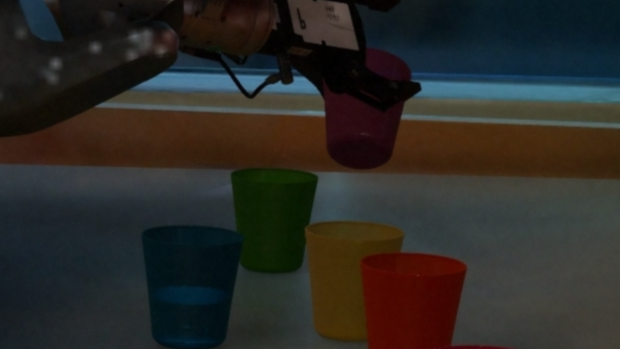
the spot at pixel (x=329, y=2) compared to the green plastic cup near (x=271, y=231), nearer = spot at pixel (x=329, y=2)
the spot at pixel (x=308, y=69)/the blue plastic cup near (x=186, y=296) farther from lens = spot at pixel (x=308, y=69)
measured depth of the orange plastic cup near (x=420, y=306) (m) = 1.61
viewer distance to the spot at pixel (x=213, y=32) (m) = 1.58
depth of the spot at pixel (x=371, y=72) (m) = 1.68
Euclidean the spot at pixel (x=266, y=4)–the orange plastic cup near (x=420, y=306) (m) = 0.25
